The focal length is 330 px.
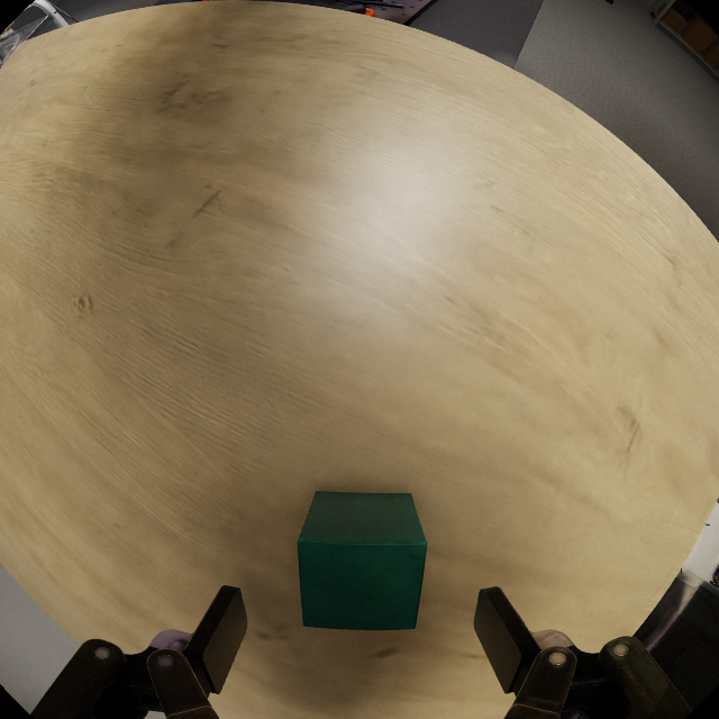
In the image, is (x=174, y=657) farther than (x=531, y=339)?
No

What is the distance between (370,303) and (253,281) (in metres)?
0.06

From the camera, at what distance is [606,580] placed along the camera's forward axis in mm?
161

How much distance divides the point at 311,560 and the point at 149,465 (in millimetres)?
119

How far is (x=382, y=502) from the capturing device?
0.489 ft

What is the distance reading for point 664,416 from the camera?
16.0 centimetres

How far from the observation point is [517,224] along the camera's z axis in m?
0.16

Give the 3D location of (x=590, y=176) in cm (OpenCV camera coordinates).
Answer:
(15.2, -12.0, 16.0)

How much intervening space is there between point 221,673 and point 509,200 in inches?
9.68

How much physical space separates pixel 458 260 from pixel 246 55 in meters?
0.22

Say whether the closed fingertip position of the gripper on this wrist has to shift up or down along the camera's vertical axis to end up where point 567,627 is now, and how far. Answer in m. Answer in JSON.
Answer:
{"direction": "down", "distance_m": 0.115}

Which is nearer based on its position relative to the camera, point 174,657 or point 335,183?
point 174,657

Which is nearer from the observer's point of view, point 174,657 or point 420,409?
point 174,657

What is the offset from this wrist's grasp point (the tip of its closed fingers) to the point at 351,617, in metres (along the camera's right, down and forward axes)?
(-0.004, 0.019, 0.005)

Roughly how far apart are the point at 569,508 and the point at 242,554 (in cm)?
19.7

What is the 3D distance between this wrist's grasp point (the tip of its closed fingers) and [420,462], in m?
0.07

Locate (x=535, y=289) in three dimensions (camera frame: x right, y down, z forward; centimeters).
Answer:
(9.5, -3.8, 16.1)

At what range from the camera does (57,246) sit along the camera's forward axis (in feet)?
0.54

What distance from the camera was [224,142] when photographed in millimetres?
163

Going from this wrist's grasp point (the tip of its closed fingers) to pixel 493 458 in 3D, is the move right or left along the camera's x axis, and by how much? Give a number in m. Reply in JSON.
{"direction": "right", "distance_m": 0.070}

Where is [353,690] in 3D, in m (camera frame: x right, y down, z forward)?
(-0.005, 0.250, 0.163)

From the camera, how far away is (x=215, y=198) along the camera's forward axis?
16.3 centimetres

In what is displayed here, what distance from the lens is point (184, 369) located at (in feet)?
0.54

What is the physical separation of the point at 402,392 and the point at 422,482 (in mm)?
49

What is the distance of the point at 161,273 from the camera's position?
0.537 ft
